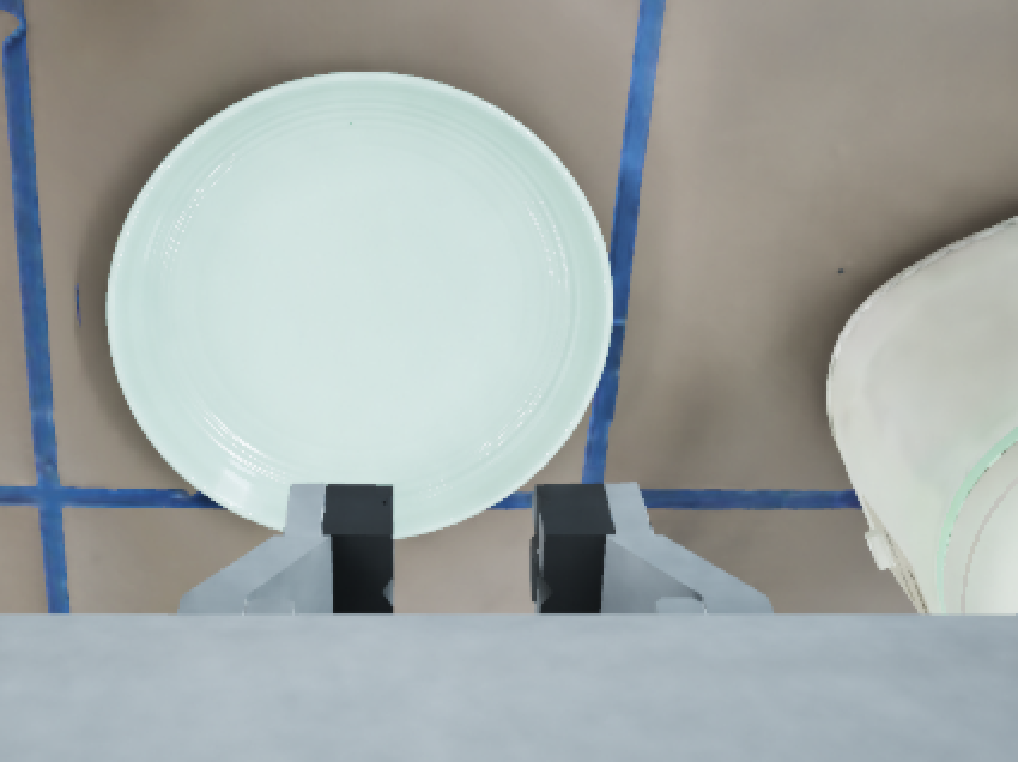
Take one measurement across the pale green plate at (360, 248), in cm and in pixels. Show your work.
Actual size ≈ 19.9 cm
Edges: (107, 305), (613, 305)
Size in pixels = 613 − 107 = 506 px
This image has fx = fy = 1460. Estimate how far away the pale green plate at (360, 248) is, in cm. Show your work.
Depth = focal length × actual size / size in pixels = 1460 × 19.9 / 506 = 57.4 cm
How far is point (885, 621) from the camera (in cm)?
15.7
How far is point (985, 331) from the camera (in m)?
0.516
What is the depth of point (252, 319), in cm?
59.0
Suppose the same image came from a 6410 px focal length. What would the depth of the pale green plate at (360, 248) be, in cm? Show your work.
Depth = focal length × actual size / size in pixels = 6410 × 19.9 / 506 = 252.1 cm
